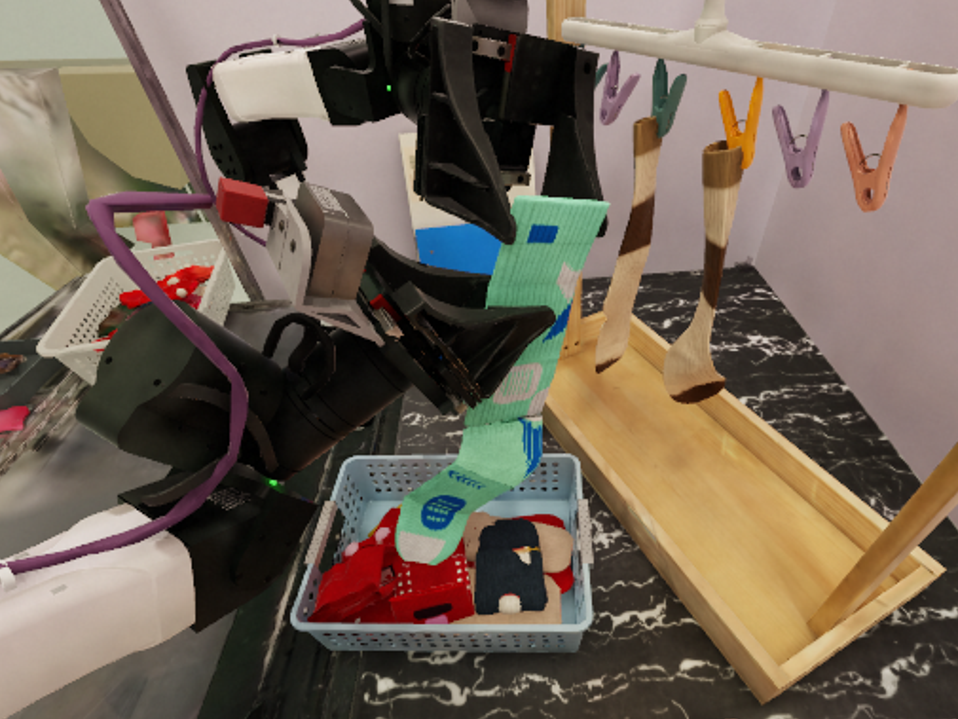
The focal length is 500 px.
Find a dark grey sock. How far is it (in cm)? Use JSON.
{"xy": [507, 583], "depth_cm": 52.7}
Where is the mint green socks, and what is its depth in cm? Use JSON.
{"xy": [552, 255], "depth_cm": 33.9}
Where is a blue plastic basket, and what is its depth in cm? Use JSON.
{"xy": [537, 501], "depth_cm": 66.0}
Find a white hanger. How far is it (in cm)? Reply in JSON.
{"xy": [708, 36], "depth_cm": 38.4}
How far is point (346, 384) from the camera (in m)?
0.29
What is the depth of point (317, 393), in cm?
29.1
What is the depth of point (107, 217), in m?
0.18
